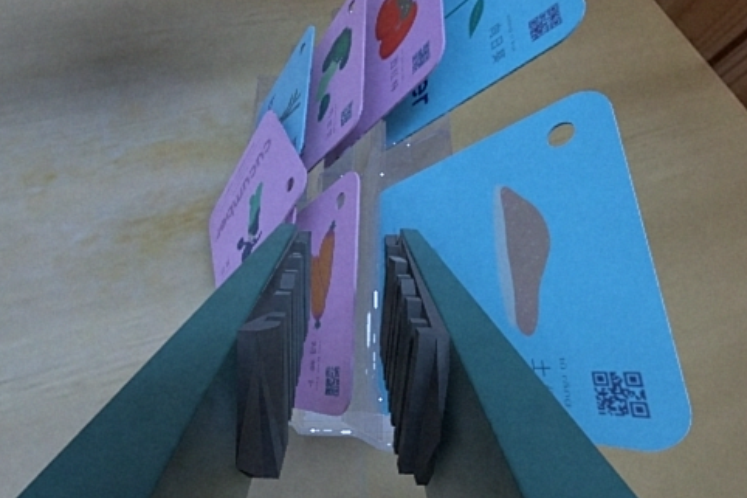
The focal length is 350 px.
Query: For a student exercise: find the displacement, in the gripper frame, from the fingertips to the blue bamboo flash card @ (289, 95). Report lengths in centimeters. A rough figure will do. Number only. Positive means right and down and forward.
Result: [-3, -5, 12]
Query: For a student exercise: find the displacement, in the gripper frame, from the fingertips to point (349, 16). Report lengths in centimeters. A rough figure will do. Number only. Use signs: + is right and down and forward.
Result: [0, -8, 11]
